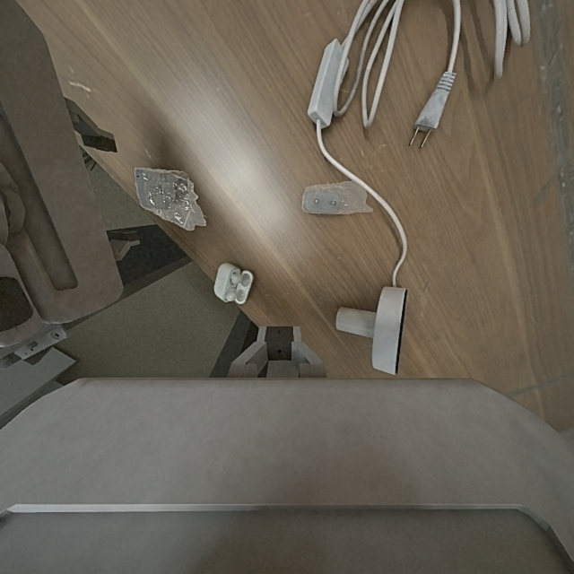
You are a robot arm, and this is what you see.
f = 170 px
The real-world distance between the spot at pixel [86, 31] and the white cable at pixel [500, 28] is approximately 38 centimetres.
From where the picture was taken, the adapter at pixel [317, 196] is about 19 centimetres away.
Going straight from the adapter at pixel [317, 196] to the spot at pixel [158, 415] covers 21 centimetres.
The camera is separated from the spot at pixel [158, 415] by 7 centimetres.
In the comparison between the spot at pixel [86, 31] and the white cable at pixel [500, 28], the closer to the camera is the white cable at pixel [500, 28].
